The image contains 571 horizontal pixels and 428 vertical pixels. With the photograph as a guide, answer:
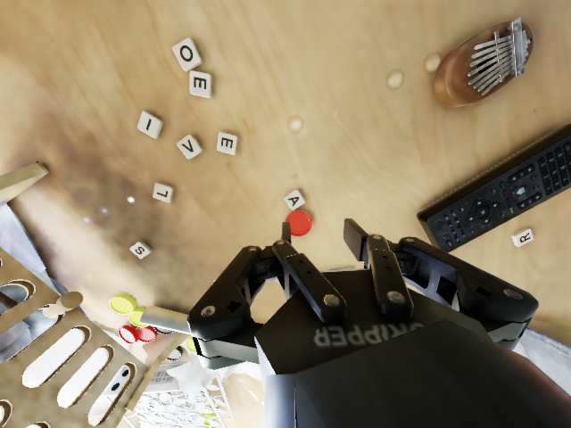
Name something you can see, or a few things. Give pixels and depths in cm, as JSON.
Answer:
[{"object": "game rack", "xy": [30, 411], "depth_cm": 15.2}, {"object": "kalimba", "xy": [468, 69], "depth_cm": 15.6}, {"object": "black remote control", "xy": [539, 184], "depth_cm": 18.1}, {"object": "red disc", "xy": [299, 223], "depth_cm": 21.7}]

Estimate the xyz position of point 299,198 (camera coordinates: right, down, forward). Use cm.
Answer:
(1.5, -1.7, 20.7)

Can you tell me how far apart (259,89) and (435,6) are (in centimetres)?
16.2

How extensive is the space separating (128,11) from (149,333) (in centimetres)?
37.7

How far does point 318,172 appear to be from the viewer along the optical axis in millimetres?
202

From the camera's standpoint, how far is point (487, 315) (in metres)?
0.07

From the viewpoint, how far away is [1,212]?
208mm

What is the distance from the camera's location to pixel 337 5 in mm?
155

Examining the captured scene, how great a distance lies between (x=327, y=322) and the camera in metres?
0.07

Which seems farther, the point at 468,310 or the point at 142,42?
the point at 142,42

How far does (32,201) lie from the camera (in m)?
0.21

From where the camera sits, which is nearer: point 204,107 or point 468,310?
point 468,310

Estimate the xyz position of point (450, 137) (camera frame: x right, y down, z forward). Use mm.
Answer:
(169, -78, 190)

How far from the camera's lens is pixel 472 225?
196mm

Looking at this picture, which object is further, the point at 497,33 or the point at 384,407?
the point at 497,33

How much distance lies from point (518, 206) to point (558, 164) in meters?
0.05

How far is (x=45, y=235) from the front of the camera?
0.23 meters

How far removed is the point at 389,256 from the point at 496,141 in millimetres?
213
